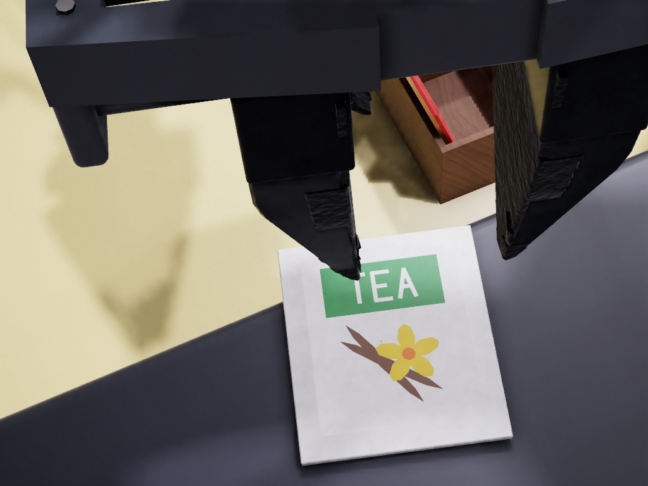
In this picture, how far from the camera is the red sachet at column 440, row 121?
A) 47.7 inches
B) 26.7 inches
B
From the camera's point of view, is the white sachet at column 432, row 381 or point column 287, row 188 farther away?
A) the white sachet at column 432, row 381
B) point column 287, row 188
A
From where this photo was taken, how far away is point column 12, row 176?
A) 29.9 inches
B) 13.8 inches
A
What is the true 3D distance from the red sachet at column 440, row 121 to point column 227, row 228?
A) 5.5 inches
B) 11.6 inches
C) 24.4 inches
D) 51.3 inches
A
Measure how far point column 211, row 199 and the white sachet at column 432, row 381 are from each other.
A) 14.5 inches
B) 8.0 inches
A
